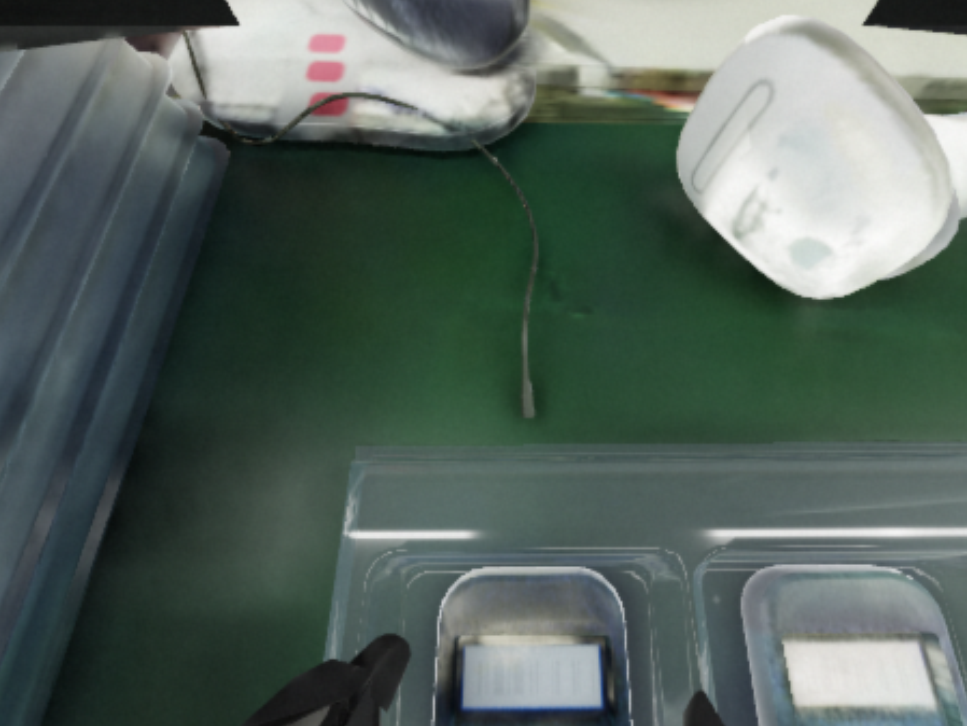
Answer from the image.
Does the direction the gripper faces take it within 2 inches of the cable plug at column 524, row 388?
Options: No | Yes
No
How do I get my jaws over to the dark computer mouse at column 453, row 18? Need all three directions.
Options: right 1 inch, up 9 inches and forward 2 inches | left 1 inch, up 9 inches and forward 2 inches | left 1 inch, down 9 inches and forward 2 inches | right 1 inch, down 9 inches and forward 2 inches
left 1 inch, up 9 inches and forward 2 inches
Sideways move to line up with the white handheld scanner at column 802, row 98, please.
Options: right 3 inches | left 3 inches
right 3 inches
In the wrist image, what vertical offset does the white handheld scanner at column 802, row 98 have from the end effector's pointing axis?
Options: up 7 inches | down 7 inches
up 7 inches
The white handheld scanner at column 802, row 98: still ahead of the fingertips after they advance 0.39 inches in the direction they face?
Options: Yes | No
Yes
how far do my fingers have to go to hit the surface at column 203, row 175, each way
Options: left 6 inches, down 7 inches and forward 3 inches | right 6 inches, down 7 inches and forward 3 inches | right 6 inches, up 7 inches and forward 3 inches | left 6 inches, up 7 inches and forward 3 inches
left 6 inches, up 7 inches and forward 3 inches
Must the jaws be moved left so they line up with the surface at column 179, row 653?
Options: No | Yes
Yes
